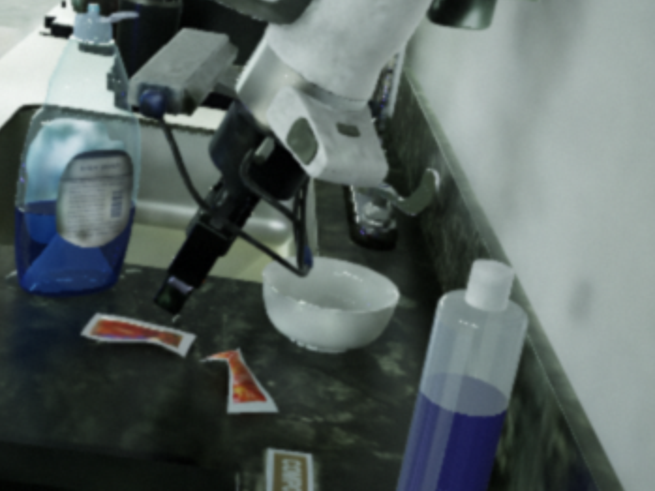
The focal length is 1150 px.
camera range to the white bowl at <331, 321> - 93.2 cm
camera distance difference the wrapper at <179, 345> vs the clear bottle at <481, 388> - 22.9 cm
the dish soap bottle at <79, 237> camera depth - 96.9 cm
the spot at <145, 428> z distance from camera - 80.5 cm
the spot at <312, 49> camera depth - 77.8 cm
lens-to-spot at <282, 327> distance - 95.5 cm
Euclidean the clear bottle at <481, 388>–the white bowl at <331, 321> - 25.1 cm
